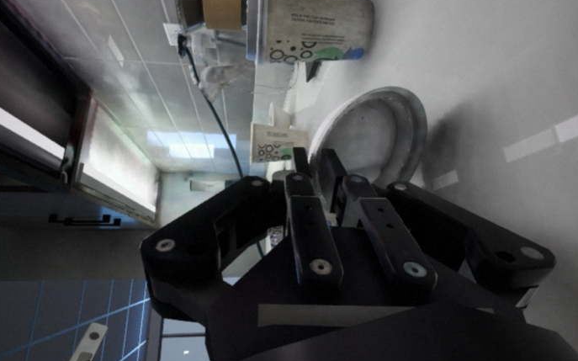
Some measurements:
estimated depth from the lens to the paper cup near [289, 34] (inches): 11
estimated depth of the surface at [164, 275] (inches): 3
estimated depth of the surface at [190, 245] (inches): 3
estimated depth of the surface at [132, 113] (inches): 40
